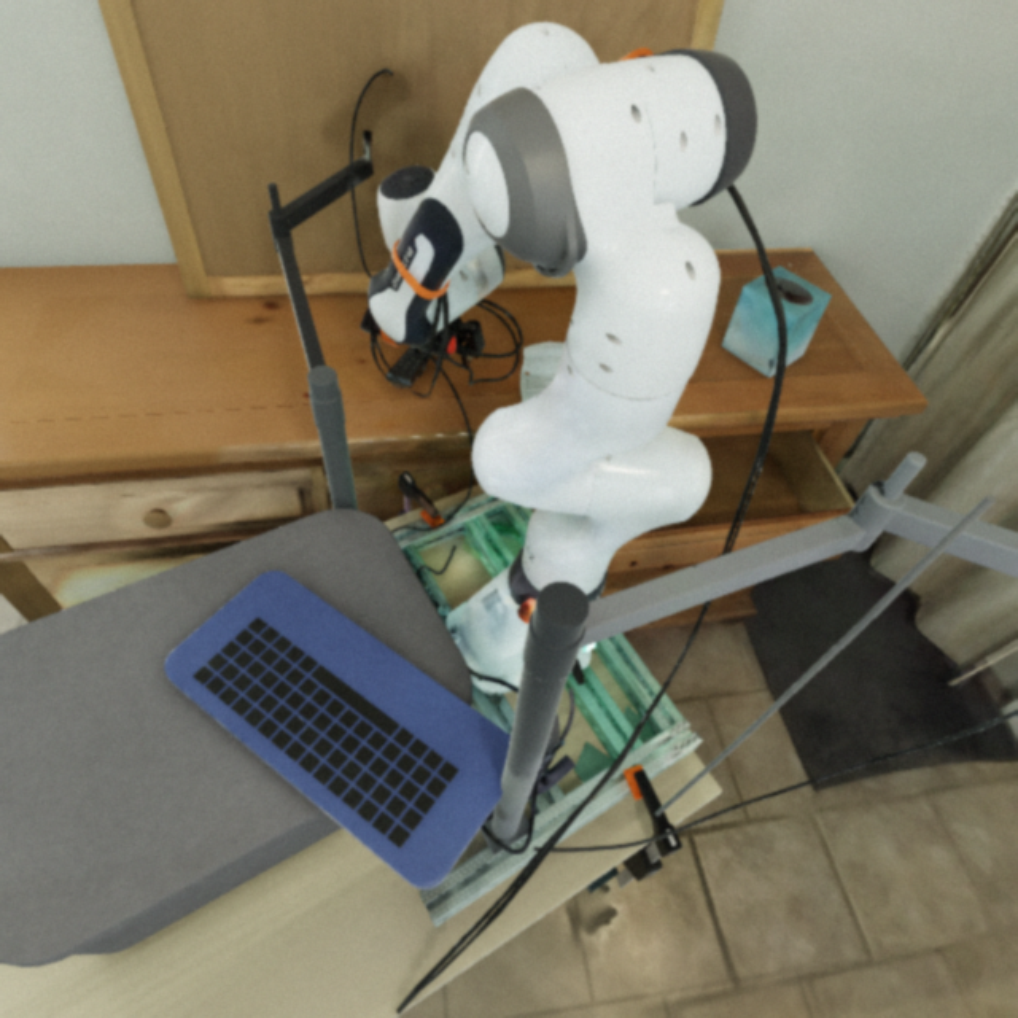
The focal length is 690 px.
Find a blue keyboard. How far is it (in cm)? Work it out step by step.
Pixel: (345, 740)
Opposite edges: (221, 608), (480, 827)
Span in pixels = sqrt((480 - 221)**2 + (827 - 608)**2) = 339 px
Actual span ~ 37.8 cm
Distance = focal length * actual span / span in pixels = 690 * 37.8 / 339 = 76.9 cm
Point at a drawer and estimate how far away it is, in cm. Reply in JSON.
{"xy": [225, 493], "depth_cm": 118.5}
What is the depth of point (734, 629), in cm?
192.9
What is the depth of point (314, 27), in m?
1.00
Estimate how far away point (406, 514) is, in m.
1.16
